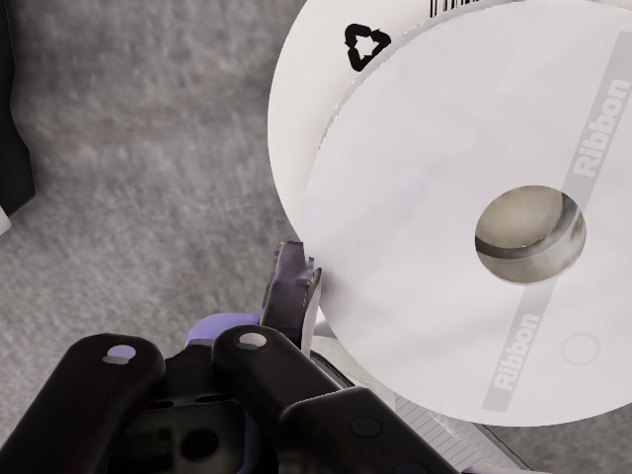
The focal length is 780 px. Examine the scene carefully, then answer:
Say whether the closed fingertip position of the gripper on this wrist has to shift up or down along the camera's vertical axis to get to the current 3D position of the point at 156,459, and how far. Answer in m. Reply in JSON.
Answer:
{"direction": "down", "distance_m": 0.022}

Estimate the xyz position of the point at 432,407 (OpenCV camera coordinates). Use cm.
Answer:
(2.3, 3.4, 15.6)

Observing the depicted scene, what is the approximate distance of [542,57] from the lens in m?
0.128

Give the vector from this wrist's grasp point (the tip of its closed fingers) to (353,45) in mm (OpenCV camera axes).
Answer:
(-31, -51, 0)

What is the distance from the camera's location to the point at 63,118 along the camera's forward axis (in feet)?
0.715

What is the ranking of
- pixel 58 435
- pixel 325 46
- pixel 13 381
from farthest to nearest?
pixel 13 381 → pixel 325 46 → pixel 58 435

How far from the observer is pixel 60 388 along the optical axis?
102 mm

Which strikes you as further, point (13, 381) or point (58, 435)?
point (13, 381)

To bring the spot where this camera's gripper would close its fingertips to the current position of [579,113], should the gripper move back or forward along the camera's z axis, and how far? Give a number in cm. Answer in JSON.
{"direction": "back", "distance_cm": 3.7}

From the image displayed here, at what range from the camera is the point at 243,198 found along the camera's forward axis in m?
0.235

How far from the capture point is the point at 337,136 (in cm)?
13.6

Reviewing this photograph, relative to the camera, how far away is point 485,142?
134 millimetres

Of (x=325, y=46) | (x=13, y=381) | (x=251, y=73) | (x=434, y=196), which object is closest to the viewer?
(x=434, y=196)

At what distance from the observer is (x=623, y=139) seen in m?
0.132

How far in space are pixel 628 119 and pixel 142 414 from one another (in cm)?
9.1

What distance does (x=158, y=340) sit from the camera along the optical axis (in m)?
0.255

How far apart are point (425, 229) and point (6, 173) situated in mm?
131

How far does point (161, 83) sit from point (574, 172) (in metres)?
0.121

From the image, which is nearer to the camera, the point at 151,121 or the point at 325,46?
the point at 325,46

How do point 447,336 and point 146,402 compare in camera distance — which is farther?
point 447,336

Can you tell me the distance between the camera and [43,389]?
3.99 inches

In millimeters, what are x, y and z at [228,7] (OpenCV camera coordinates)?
(-24, -63, 212)

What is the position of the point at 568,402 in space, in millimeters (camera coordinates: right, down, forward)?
(49, 32, 153)

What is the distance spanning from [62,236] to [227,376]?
0.150 meters

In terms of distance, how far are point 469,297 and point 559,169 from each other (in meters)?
0.029

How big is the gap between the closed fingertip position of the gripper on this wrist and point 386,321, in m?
0.032

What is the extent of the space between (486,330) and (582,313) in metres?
0.018
